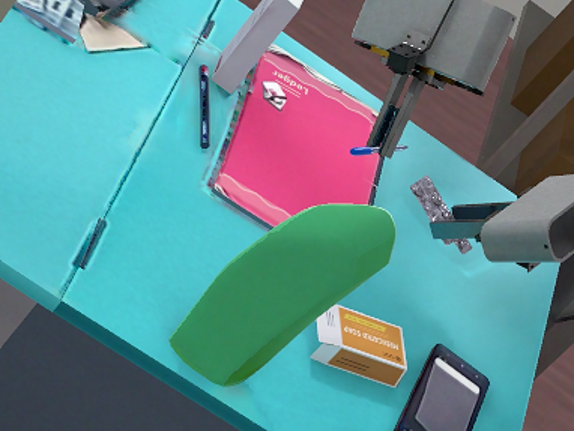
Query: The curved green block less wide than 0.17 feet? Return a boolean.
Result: False
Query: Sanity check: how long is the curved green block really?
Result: Approximately 0.8 feet
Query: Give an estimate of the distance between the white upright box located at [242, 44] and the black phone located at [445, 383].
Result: Approximately 1.5 feet
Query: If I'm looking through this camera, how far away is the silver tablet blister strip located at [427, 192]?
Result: Approximately 8.2 feet
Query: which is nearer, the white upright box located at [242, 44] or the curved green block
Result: The curved green block
